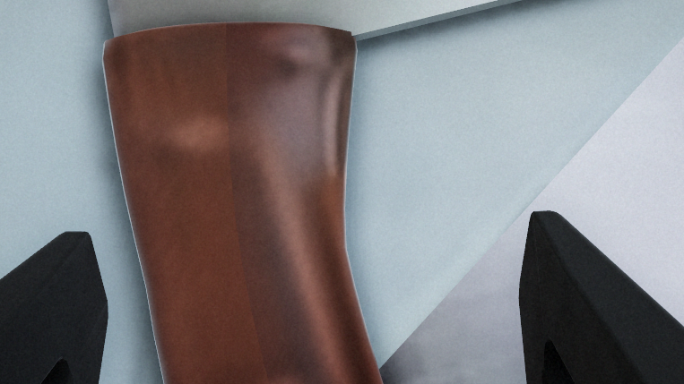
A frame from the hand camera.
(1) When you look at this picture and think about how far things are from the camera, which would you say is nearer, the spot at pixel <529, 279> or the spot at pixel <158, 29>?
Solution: spot at pixel <529, 279>
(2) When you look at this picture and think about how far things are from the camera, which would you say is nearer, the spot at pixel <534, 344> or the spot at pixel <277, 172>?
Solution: spot at pixel <534, 344>
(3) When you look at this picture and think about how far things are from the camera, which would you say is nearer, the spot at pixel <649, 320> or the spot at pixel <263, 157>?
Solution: spot at pixel <649, 320>
